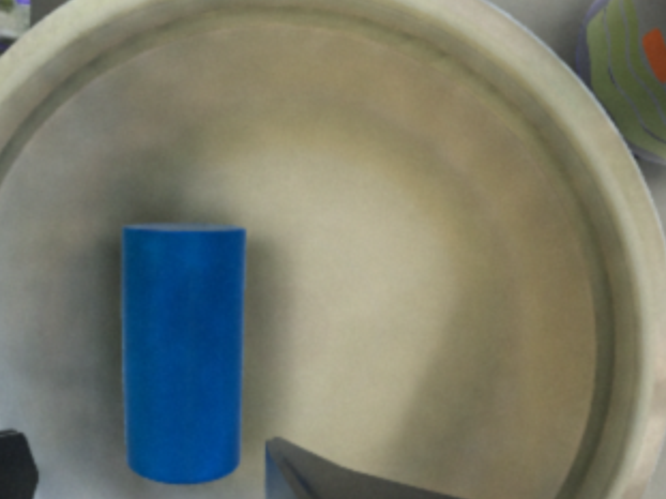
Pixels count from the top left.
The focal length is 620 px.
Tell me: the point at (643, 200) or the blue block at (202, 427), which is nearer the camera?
For the point at (643, 200) versus the blue block at (202, 427), closer to the camera is the point at (643, 200).
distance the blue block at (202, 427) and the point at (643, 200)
In the real scene, the blue block at (202, 427) and the point at (643, 200) are separated by 10.2 cm, point to point.
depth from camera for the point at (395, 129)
Along the camera's viewing axis, the point at (395, 129) is 14.3 cm out.
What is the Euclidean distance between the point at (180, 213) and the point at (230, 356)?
The distance separating the point at (180, 213) and the point at (230, 356) is roughly 4.2 cm.
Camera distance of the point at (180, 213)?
The distance from the camera to the point at (180, 213) is 15.7 cm.
